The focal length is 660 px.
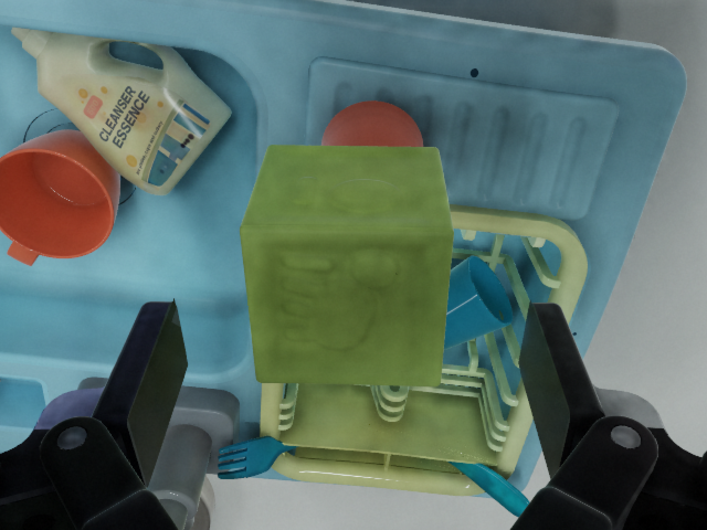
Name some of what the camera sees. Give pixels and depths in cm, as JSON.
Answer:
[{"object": "orange container", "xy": [33, 180], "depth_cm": 33.9}, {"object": "blue toy fork", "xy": [256, 460], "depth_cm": 35.3}, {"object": "blue utensil", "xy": [479, 477], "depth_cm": 36.3}, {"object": "light green block", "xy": [323, 289], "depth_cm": 17.4}]

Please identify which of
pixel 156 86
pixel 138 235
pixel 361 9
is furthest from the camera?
pixel 138 235

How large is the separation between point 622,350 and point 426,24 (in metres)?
0.301

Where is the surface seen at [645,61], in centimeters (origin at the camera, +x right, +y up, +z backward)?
(10.9, 7.6, -24.7)

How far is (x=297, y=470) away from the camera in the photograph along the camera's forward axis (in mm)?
370

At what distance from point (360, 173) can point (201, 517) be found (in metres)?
0.427

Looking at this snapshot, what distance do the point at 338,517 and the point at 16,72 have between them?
1.371ft

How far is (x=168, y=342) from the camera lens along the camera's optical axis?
0.498 ft

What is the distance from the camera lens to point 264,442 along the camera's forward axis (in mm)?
349

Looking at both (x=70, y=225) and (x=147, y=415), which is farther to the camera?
(x=70, y=225)

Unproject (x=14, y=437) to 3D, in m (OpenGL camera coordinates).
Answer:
(-0.188, -0.096, -0.371)

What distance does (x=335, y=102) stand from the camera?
0.840 ft

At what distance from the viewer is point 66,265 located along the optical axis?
1.228ft

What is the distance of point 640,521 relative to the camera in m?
0.119

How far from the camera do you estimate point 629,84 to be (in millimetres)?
251

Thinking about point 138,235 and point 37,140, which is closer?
point 37,140

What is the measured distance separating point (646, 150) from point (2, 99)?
0.966 feet

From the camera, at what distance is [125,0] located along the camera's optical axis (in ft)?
0.784
